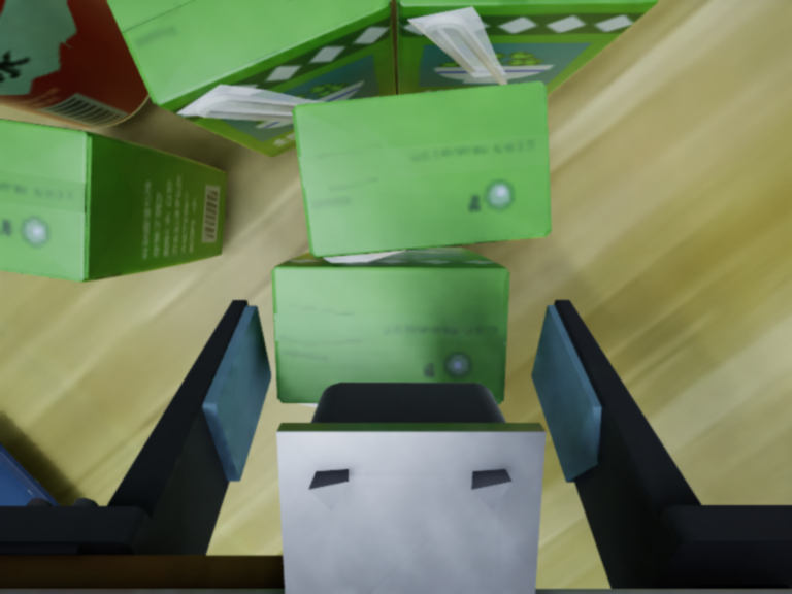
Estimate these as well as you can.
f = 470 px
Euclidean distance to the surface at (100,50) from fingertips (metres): 0.15
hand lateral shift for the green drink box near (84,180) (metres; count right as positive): -0.08
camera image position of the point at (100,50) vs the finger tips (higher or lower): higher
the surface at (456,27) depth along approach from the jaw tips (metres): 0.03
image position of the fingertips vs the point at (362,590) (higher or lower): higher
